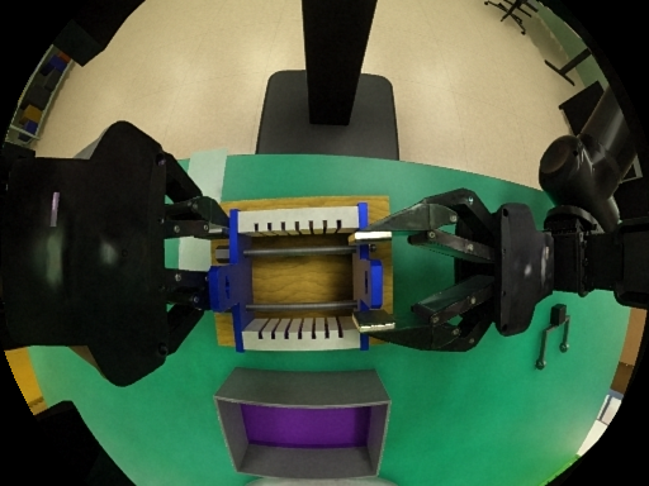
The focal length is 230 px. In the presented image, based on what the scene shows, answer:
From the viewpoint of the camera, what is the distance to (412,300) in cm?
22.2

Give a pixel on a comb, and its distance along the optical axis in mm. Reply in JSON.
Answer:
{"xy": [250, 219], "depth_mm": 148}

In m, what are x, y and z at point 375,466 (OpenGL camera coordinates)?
(0.052, -0.225, -0.153)

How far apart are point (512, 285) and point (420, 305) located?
6.2cm

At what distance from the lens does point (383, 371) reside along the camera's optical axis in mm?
217

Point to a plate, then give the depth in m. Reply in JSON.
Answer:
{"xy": [240, 291], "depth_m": 0.148}

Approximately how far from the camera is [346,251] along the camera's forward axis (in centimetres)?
16.3

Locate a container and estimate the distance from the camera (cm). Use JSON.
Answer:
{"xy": [346, 414], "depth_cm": 21.0}

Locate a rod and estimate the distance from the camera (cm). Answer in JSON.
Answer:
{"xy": [328, 306], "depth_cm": 16.0}

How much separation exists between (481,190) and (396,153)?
68.5 centimetres

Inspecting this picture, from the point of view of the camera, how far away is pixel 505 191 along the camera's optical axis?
0.231 m

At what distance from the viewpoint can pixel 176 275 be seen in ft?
0.296

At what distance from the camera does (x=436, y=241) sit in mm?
118

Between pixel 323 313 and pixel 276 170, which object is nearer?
pixel 323 313

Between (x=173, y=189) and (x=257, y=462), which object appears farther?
(x=257, y=462)

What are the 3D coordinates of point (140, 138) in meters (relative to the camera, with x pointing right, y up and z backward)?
(-0.063, 0.036, -0.056)

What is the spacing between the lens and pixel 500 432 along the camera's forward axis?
0.701 feet

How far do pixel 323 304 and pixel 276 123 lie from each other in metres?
0.877

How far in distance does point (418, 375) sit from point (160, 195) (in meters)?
0.278

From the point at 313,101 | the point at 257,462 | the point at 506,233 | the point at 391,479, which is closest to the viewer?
the point at 506,233

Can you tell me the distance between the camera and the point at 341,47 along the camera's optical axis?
0.437m
